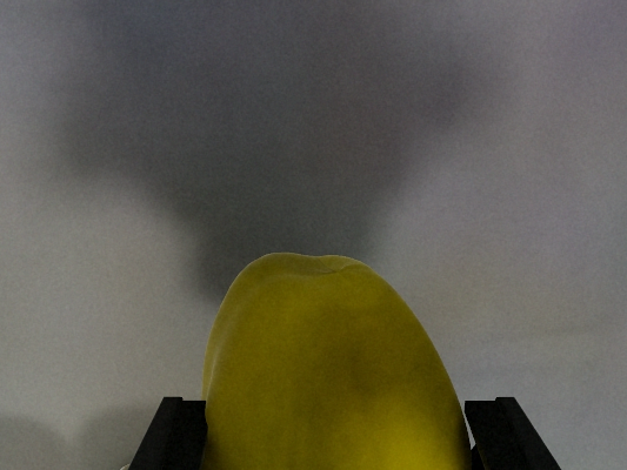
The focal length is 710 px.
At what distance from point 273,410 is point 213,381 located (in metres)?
0.022

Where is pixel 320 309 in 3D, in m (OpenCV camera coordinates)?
(0.002, 0.017, 0.157)

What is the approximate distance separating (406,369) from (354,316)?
1.7 centimetres

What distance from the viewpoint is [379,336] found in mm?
160

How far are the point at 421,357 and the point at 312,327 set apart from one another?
1.07 inches

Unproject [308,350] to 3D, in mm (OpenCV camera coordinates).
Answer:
(-1, 25, 152)

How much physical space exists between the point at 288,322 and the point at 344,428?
0.026m

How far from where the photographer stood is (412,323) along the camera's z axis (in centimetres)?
16.4

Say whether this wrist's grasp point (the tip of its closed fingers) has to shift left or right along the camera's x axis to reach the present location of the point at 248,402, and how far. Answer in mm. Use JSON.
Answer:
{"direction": "left", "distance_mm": 20}

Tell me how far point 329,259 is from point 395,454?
52mm

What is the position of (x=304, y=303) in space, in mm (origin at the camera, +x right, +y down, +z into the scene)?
(-2, 15, 157)

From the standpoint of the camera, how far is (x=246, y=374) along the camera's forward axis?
0.151m

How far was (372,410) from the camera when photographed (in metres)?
0.157

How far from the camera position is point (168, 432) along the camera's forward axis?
15.7cm

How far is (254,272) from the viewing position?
0.570ft

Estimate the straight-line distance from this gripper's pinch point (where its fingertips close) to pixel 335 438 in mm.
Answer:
29

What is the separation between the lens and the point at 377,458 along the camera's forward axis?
0.157 meters

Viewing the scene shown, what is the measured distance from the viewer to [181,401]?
17.0 centimetres

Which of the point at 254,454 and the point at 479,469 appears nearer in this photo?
the point at 254,454

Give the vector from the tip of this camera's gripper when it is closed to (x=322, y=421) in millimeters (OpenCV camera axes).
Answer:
(-4, -9, -30)

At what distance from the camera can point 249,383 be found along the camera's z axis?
0.150 m

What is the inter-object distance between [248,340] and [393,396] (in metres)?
0.035
